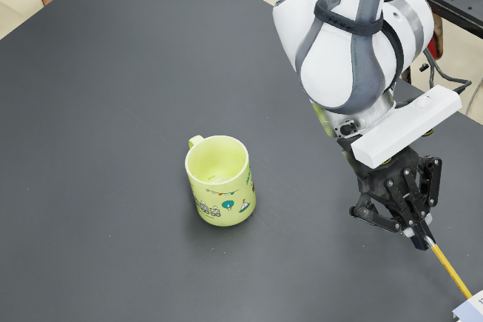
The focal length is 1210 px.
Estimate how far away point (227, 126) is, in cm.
177.4
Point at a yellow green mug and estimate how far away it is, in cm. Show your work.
Location: (223, 206)
Edges: (212, 136), (228, 225)
Size in the image = sqrt((228 - 212)^2 + (225 - 136)^2) = 90 px
True size ≈ 12.5 cm
Depth = focal length * true size / size in the image = 1210 * 12.5 / 90 = 168.1 cm
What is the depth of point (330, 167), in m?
1.695
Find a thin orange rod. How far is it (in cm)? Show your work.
Location: (463, 286)
Edges: (425, 235), (469, 297)
Size in the image = sqrt((469 - 425)^2 + (297 - 235)^2) = 76 px
True size ≈ 9.0 cm
Depth = focal length * true size / size in the image = 1210 * 9.0 / 76 = 143.3 cm
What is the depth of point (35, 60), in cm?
192.7
